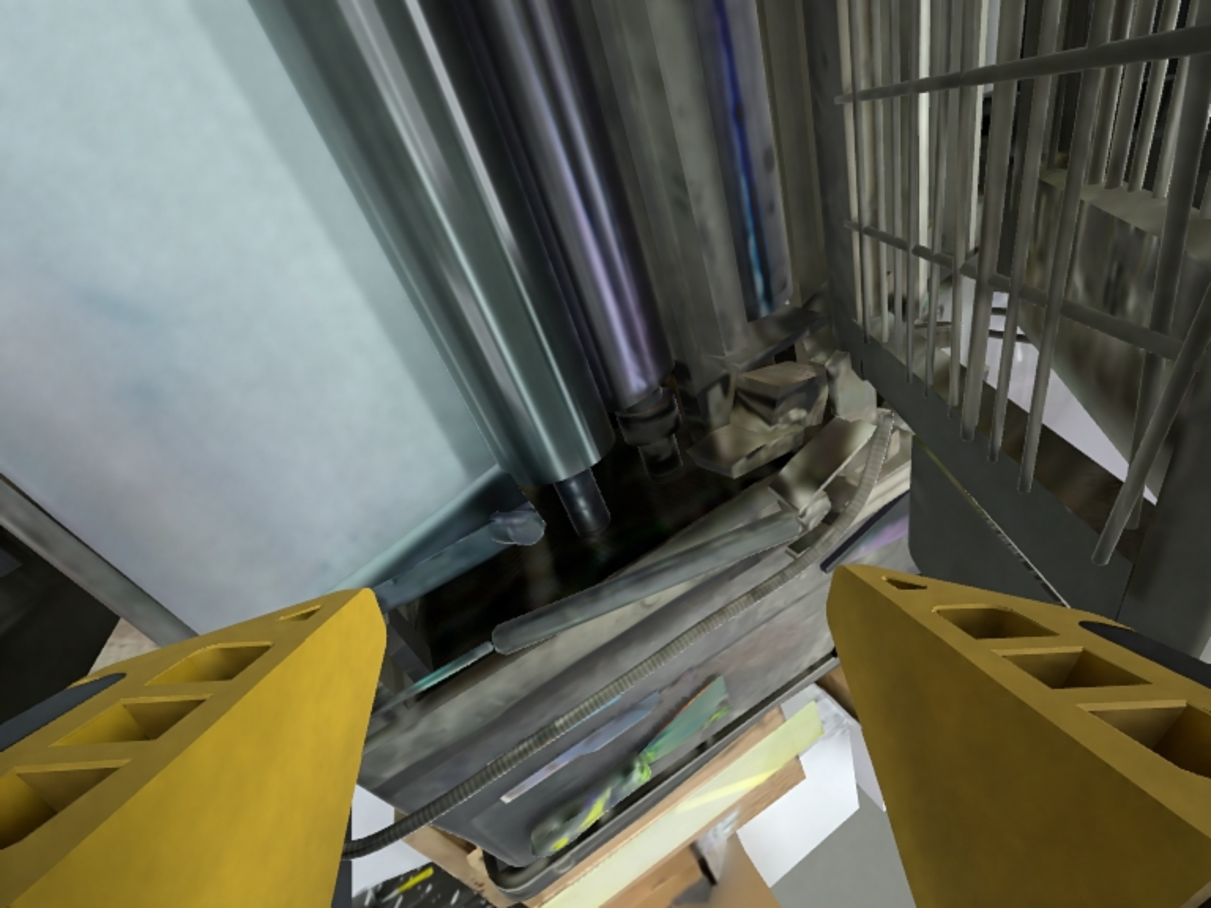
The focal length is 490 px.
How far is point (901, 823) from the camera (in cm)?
7.6
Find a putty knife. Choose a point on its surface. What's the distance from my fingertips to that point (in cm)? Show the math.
Where the fingertips would meet: pixel (606, 594), depth ≈ 9.7 cm
Putty knife: pixel (691, 718), depth ≈ 42.4 cm
Ahead = object depth − fingertip depth = 42.4 − 9.7 = 32.7 cm
Right of the fingertips ≈ 7.3 cm
Down from the fingertips ≈ 19.9 cm
Total distance = √(ahead² + right² + down²) = √(32.7² + 7.3² + 19.9²) = 39.0 cm
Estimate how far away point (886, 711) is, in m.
0.079
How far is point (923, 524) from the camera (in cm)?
24.8
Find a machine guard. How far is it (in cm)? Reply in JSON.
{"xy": [1148, 265], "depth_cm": 16.2}
